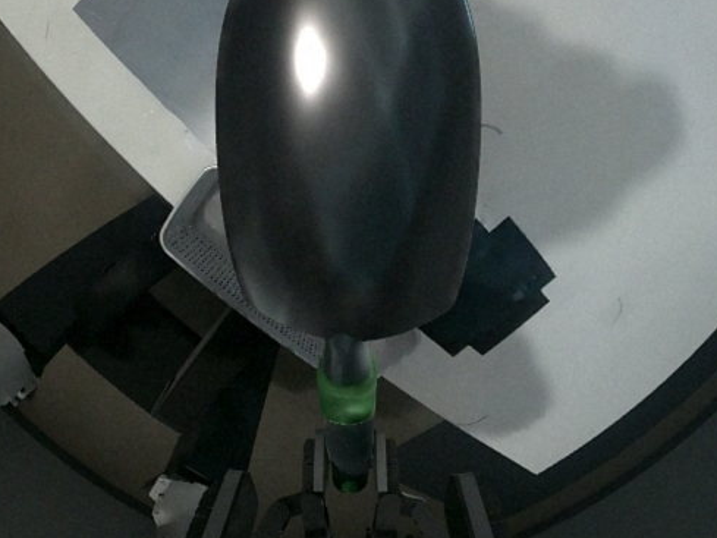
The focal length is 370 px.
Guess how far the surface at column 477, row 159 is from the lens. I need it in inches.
3.5 inches
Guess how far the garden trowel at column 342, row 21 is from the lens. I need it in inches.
2.5 inches
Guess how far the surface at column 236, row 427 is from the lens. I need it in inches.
31.4 inches
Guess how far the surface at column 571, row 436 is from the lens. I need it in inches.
20.5 inches
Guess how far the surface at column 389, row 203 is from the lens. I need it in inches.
3.5 inches
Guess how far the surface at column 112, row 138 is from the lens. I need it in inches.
11.8 inches
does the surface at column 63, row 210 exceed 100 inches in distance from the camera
no
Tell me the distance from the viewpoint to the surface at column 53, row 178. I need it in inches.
41.3 inches
